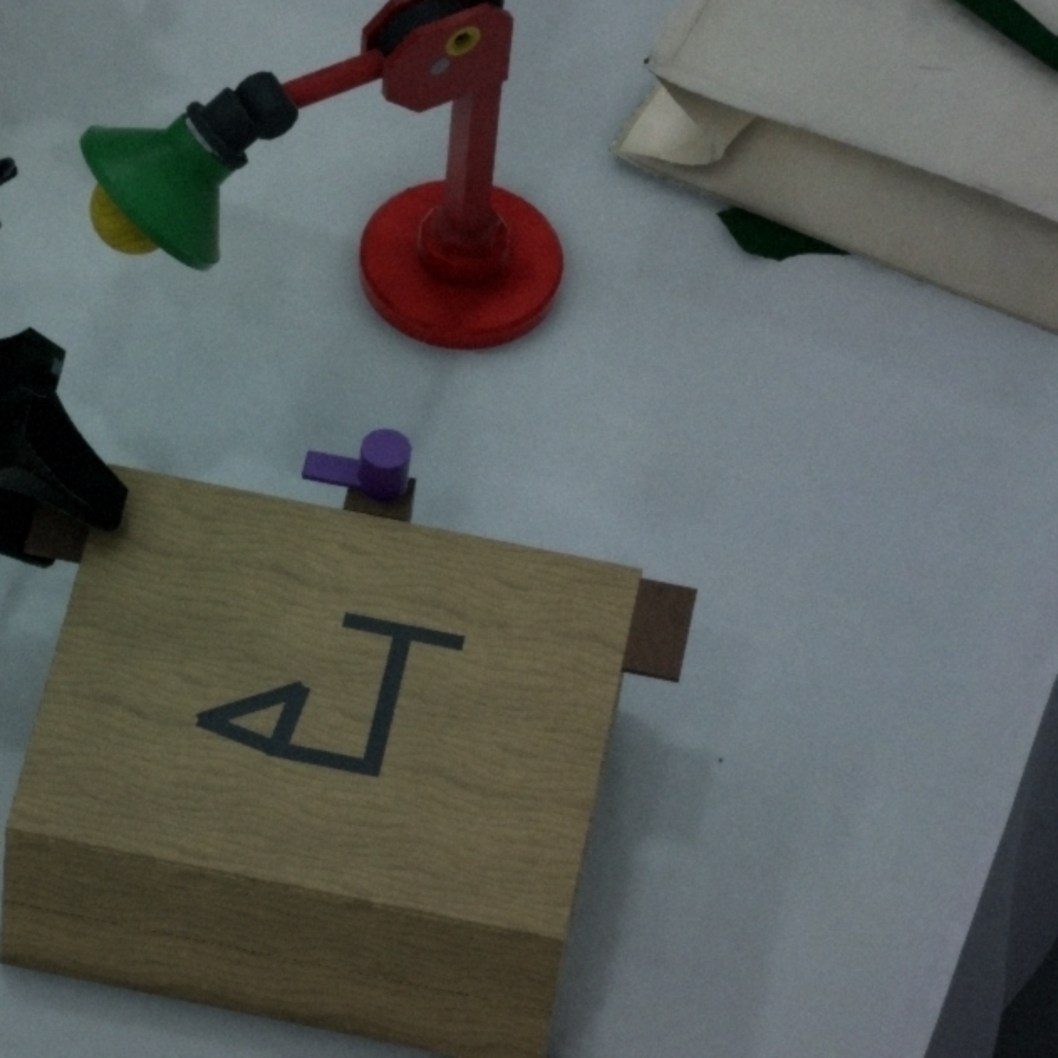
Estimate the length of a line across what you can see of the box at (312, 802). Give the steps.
True size ≈ 23.9 cm
Endpoints: (269, 1017), (389, 429)
Apparent size = √((389 - 269)² + (1017 - 429)²) = 600 px
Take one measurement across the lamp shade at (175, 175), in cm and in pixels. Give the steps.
True size ≈ 4.4 cm
Endpoints: (128, 217), (206, 149)
Apparent size = √((206 - 128)² + (217 - 149)²) = 103 px
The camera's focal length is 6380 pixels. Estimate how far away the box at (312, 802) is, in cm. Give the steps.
Distance from the camera = focal length · true size / apparent size = 6380 · 23.9 / 600 = 254.1 cm
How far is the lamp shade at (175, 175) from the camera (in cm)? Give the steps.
Distance from the camera = focal length · true size / apparent size = 6380 · 4.4 / 103 = 272.5 cm
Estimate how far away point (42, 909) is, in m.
2.48
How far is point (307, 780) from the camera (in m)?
2.46
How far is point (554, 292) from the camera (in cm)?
273.1
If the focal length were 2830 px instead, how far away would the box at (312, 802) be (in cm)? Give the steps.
Distance from the camera = focal length · true size / apparent size = 2830 · 23.9 / 600 = 112.7 cm
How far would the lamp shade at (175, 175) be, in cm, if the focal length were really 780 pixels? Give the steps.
Distance from the camera = focal length · true size / apparent size = 780 · 4.4 / 103 = 33.3 cm
